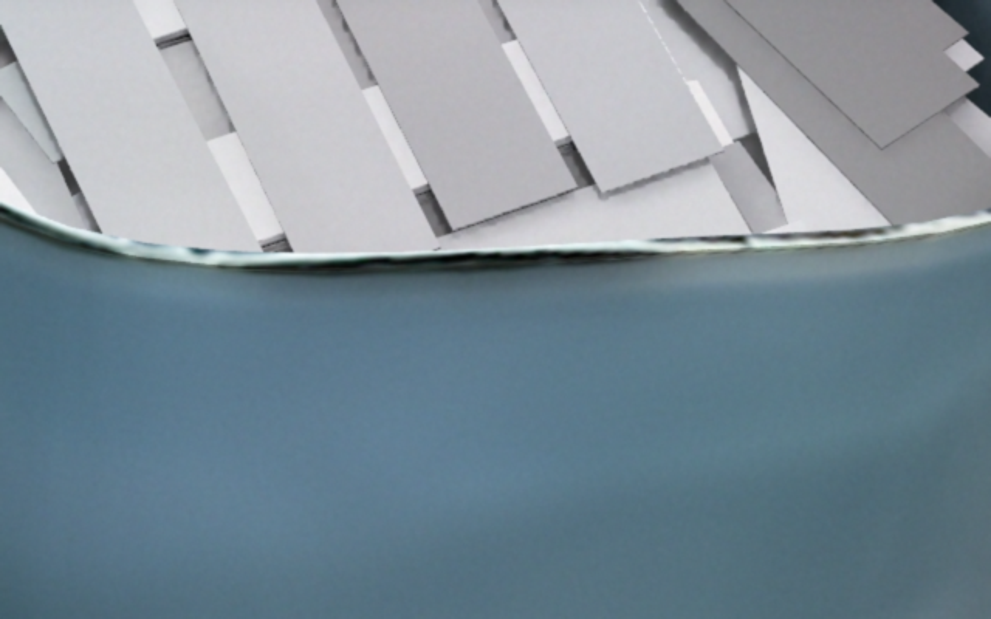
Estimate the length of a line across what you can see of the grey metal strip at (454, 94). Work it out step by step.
Real span ≈ 3.7 cm
Edges: (398, 124), (512, 65)
Span in pixels = √((512 − 398)² + (124 − 65)²) = 128 px
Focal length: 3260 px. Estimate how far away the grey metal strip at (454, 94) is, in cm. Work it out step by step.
Distance = focal length × real span ÷ span in pixels = 3260 × 3.7 ÷ 128 = 94.2 cm
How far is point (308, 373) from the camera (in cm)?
68.7
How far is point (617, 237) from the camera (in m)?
0.864
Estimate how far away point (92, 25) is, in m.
0.896
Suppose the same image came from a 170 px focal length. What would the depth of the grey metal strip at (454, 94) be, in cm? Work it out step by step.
Distance = focal length × real span ÷ span in pixels = 170 × 3.7 ÷ 128 = 4.9 cm
